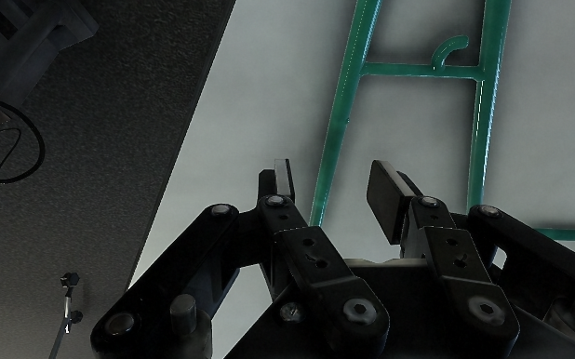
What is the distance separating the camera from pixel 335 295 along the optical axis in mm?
75

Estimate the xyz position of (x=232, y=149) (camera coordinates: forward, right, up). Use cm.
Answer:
(18.3, -2.8, 1.5)

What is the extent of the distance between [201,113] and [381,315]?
12.4 centimetres

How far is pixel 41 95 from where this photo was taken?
1030 millimetres

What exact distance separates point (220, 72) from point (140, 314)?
0.102 metres

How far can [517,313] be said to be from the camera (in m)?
0.084

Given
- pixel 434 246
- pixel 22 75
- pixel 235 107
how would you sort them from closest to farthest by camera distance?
pixel 434 246 < pixel 235 107 < pixel 22 75

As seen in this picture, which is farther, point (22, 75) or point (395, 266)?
point (22, 75)

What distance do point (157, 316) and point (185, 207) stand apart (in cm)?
14.8

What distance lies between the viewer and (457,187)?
213mm

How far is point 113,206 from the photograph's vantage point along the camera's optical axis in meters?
1.453

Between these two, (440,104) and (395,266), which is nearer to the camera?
(395,266)

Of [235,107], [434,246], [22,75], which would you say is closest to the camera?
[434,246]

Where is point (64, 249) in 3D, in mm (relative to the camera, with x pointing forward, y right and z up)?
(1701, -1049, -329)

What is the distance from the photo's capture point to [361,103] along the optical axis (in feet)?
0.535

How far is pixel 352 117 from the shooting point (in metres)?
0.169

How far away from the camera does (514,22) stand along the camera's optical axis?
0.445ft

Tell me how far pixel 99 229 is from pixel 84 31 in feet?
3.333

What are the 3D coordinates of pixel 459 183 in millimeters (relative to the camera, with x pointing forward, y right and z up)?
(210, 99, -2)

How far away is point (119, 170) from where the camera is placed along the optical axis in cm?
128.7

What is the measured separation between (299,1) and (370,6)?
25 millimetres

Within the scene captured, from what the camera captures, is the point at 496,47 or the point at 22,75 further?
the point at 22,75
